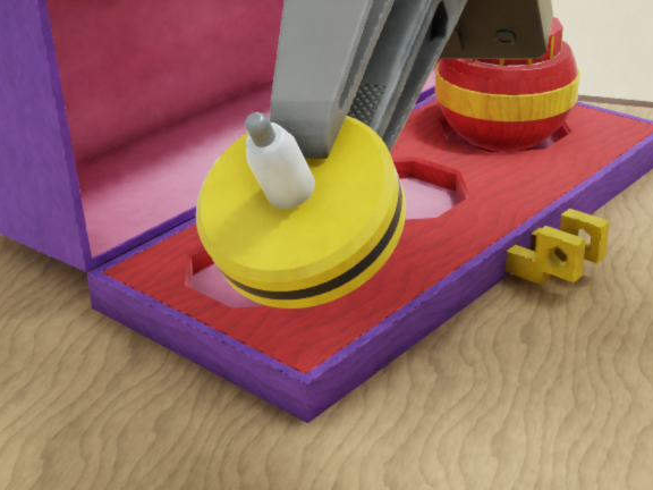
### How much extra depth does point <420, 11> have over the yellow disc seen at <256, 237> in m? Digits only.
0.035

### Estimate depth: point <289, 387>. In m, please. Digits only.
0.361

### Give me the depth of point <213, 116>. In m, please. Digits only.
0.544

